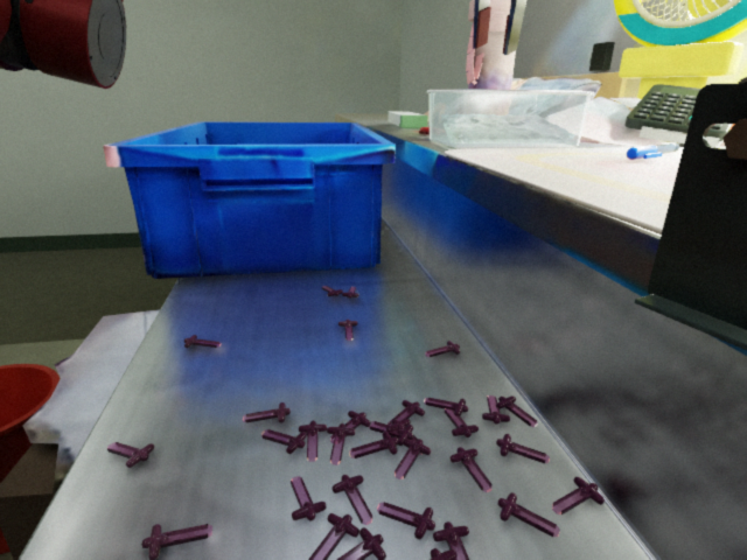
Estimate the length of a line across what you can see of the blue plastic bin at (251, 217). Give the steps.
Physical span ≈ 26.9 cm
Edges: (133, 202), (381, 190)
Span in the image = √((381 − 133)² + (202 − 190)²) = 248 px
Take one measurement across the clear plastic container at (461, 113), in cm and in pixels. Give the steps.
Physical span ≈ 18.1 cm
Edges: (429, 119), (584, 119)
Span in the image = 584 − 429 = 155 px
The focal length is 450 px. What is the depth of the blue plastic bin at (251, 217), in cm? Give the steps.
Distance = focal length × physical span / span in the image = 450 × 26.9 / 248 = 48.8 cm
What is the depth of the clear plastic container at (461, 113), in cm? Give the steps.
Distance = focal length × physical span / span in the image = 450 × 18.1 / 155 = 52.5 cm
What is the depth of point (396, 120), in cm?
89.8
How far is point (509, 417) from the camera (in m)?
0.300
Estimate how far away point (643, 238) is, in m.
0.206
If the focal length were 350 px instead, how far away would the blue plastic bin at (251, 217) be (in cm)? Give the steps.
Distance = focal length × physical span / span in the image = 350 × 26.9 / 248 = 38.0 cm
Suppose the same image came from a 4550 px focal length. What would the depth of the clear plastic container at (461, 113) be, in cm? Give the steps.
Distance = focal length × physical span / span in the image = 4550 × 18.1 / 155 = 531.3 cm
